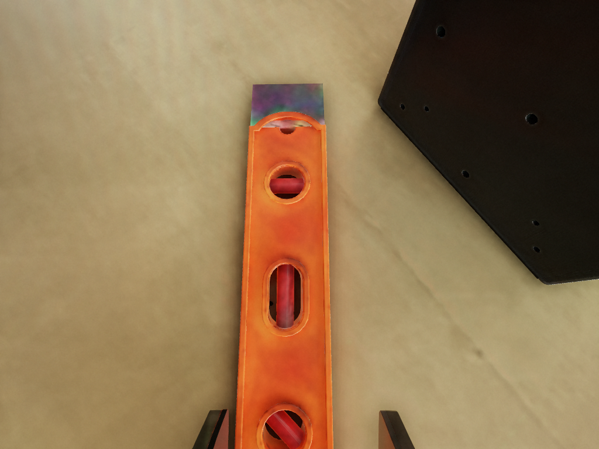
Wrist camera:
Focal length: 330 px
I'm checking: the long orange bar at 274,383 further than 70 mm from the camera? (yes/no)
Yes.

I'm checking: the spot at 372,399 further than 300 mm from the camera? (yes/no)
No.

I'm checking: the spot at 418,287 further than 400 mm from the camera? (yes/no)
No.

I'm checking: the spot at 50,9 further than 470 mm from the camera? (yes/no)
No.

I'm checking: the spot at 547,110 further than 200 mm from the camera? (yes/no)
No.

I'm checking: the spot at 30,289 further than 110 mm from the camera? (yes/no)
Yes.

